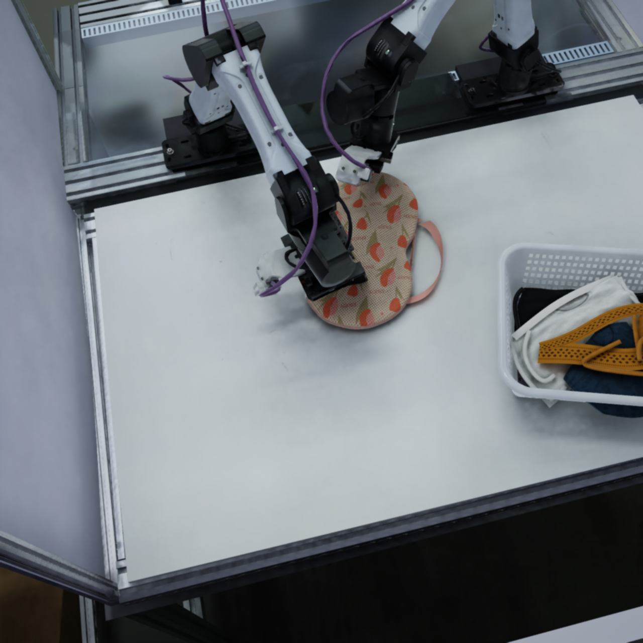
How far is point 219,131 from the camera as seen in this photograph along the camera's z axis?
1.332 meters

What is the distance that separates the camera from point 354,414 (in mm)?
1128

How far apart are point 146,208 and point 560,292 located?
764 millimetres

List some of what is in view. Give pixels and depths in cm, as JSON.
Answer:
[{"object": "mustard yellow garment", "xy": [564, 346], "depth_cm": 109.2}, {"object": "white plastic basket", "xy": [516, 259], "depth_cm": 115.6}]

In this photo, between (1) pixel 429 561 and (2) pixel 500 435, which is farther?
(1) pixel 429 561

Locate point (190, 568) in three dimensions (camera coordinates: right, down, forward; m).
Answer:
(-0.191, 0.361, 1.036)

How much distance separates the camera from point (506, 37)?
128.3 cm

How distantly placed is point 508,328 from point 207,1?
1062mm

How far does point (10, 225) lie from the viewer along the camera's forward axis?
100.9cm

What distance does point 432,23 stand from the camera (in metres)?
1.100

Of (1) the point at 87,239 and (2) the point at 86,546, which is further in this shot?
(1) the point at 87,239

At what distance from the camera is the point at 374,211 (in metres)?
1.260

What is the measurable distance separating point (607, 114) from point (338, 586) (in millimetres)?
1320

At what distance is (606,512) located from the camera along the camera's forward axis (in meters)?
1.946

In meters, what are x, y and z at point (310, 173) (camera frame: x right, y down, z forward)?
(-0.015, -0.201, 0.966)

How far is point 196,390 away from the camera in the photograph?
1.161 metres

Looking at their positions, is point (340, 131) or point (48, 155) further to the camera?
point (340, 131)

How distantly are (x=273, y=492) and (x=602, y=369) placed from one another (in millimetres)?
523
